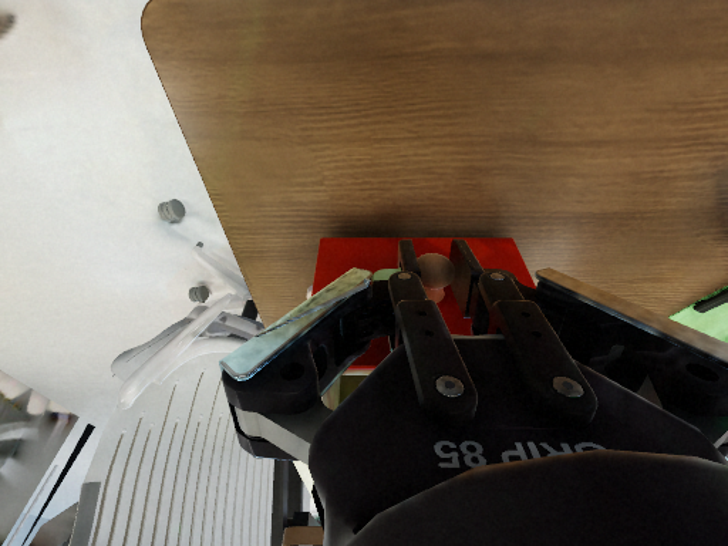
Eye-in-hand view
Q: If you measured from the camera, would the spot at [465, 401] or the spot at [435, 24] be closer? Use a full sentence.
A: Of the spot at [435, 24] and the spot at [465, 401], the one nearer the lens is the spot at [465, 401].
Q: In this picture, how far from the camera is the spot at [292, 299]? No need to be exact. Use a full sentence.
A: In this image, the depth of the spot at [292, 299] is roughly 26cm.
Q: How far does the spot at [624, 492] lie from the point of view of this shot? No need to be exact. Use a full sentence.
A: The depth of the spot at [624, 492] is 3cm.
Q: distance camera the spot at [83, 496]
No need to be exact. Use a full sentence.
A: The camera depth at the spot at [83, 496] is 50cm.
Q: Determine the distance from the spot at [464, 188] to the spot at [292, 299]. No need to be exact. Use a full sentence.
A: The distance of the spot at [464, 188] from the spot at [292, 299] is about 15cm.
Q: What's the distance to the spot at [332, 508] from the camera position? No need to be exact. Use a full sentence.
A: The estimated depth of the spot at [332, 508] from the camera is 6cm.
